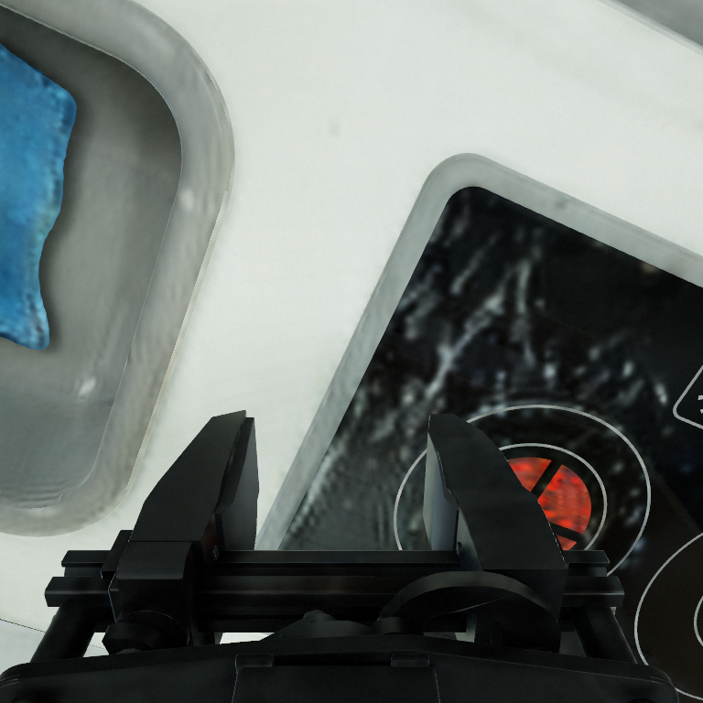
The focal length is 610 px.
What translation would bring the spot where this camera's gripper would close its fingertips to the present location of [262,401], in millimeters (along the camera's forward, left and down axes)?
(55, 27, -8)

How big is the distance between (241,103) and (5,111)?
11.2 centimetres

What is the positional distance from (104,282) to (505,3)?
0.602 feet

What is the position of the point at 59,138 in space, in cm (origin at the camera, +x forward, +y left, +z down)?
(22.5, 10.8, -7.8)

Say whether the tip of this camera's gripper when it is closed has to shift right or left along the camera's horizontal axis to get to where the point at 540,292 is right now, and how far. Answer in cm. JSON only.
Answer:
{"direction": "right", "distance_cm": 6.0}

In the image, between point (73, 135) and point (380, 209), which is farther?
point (73, 135)

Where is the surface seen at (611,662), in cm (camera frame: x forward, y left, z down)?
(9.0, -3.8, 4.6)

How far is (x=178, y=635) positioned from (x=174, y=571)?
1.2cm

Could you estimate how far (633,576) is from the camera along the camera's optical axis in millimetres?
230

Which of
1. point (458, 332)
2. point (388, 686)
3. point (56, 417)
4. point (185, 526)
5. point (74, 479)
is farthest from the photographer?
point (56, 417)

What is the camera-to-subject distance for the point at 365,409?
200mm

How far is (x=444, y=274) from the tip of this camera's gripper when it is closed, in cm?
6.5

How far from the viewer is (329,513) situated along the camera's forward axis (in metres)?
0.218

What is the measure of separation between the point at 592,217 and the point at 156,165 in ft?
0.526

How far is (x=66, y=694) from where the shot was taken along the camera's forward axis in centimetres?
9.0

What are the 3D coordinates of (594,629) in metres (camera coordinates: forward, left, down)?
(0.101, -0.040, 0.046)

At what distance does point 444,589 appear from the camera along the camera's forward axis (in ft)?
0.300

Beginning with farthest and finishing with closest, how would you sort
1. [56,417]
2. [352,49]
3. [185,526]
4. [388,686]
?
[56,417], [352,49], [185,526], [388,686]

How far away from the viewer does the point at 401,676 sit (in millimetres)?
84

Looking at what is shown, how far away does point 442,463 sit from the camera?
12.4cm

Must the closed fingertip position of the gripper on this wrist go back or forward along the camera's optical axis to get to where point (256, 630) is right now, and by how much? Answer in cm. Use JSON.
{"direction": "back", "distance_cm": 4.1}

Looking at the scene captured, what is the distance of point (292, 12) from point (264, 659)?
5.86 inches

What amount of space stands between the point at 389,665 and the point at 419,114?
0.136 meters

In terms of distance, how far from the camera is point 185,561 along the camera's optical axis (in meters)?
0.100

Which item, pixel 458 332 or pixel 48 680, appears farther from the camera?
pixel 458 332

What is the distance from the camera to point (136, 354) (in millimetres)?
193
